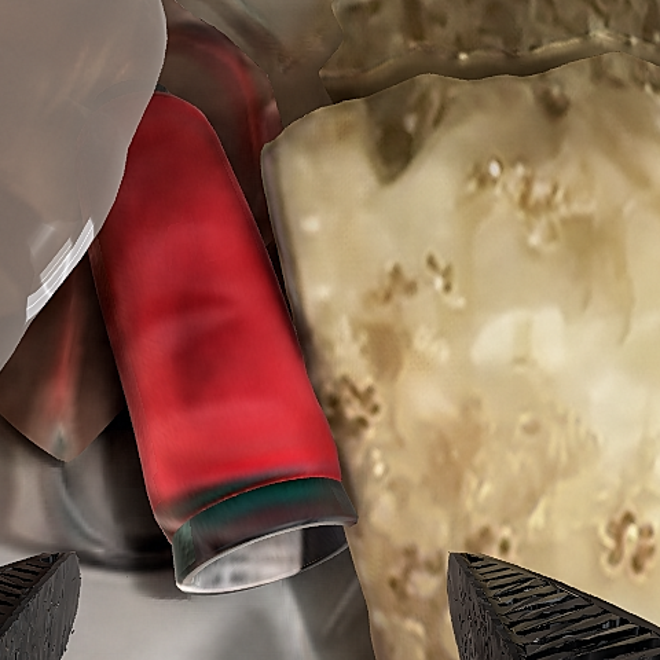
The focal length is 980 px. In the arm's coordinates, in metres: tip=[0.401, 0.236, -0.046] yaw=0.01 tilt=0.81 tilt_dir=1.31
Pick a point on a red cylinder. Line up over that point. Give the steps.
Red cylinder: pixel (193, 305)
Spot straight below the gripper: (212, 610)
Gap right in the image ~ -0.015 m
Gap up in the image ~ 0.061 m
Image right, in the arm's axes = (cos(yaw), sin(yaw)) = (cos(0.01), sin(0.01)) = (1.000, 0.010)
Image up, in the arm's axes = (-sin(yaw), cos(yaw)) = (-0.010, 1.000)
Move = gap right * image right + gap up * image up = -0.015 * (1.000, 0.010) + 0.061 * (-0.010, 1.000) = (-0.016, 0.061) m
Target = tip + move = (0.401, 0.236) + (-0.016, 0.061) = (0.385, 0.297) m
Distance to move = sqrt((-0.016)**2 + 0.061**2) = 0.063 m
Lined up already (within 0.02 m)? 0.063 >= 0.02, so no
